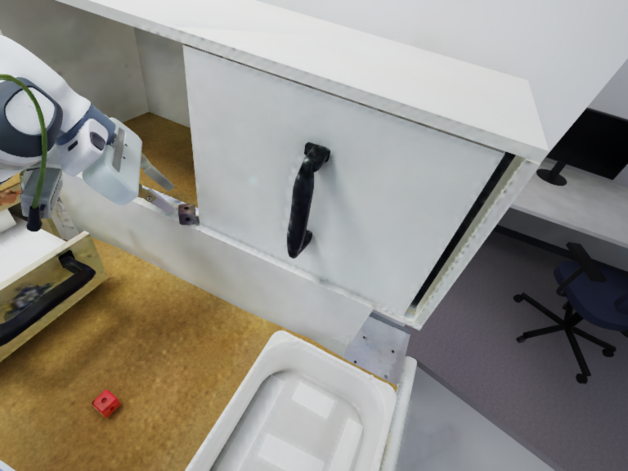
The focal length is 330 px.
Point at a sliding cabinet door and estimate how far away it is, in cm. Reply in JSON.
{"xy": [281, 177], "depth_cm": 58.1}
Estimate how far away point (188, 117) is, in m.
1.04
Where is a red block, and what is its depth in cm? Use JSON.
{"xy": [100, 404], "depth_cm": 64.9}
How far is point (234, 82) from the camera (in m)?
0.51
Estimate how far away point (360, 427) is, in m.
0.72
